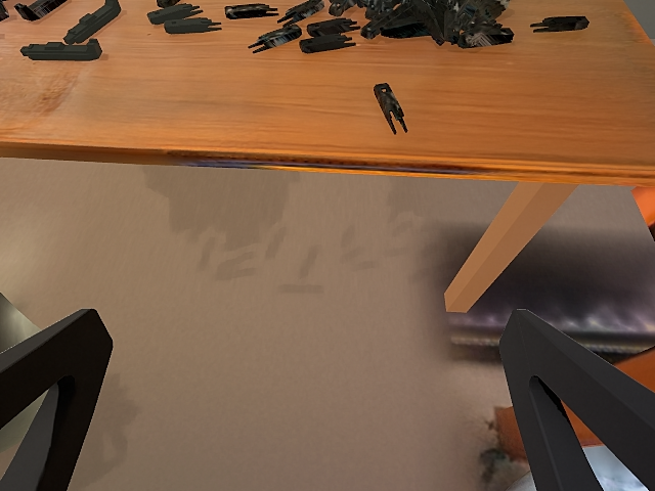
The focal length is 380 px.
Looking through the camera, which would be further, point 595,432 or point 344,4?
point 344,4

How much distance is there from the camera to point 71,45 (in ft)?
1.223

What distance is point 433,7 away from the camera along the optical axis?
1.316ft

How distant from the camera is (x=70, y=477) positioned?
0.270 feet

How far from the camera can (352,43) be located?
15.31 inches

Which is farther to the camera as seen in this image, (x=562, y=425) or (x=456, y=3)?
(x=456, y=3)

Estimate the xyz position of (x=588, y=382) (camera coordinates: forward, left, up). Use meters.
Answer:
(0.065, -0.045, -0.023)

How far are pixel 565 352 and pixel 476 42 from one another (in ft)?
1.315

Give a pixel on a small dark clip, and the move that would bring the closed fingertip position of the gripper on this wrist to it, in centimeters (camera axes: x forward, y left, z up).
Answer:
(284,38), offset (29.3, 3.9, 23.2)

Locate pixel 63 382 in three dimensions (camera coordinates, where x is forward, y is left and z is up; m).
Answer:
(0.083, 0.058, -0.030)

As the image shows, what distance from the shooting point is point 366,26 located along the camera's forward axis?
1.278 feet

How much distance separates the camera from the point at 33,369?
71 millimetres

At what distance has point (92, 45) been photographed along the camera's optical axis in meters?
0.363

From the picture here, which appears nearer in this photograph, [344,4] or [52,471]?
[52,471]

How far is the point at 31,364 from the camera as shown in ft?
0.232

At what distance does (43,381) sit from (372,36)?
41.0cm
